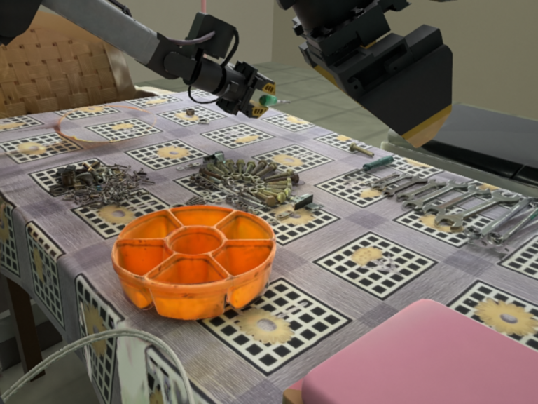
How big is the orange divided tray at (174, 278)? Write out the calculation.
Physical span ~ 18.8 cm
Edge pixels: (112, 262), (272, 262)
Apparent span = 272 - 112 = 160 px
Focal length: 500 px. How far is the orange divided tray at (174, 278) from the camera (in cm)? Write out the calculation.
Distance = focal length * physical span / apparent span = 500 * 18.8 / 160 = 58.8 cm
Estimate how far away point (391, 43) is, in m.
0.290
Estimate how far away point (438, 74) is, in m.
0.295
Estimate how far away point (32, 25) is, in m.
1.369
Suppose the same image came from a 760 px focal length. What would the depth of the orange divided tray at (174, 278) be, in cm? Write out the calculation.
Distance = focal length * physical span / apparent span = 760 * 18.8 / 160 = 89.3 cm
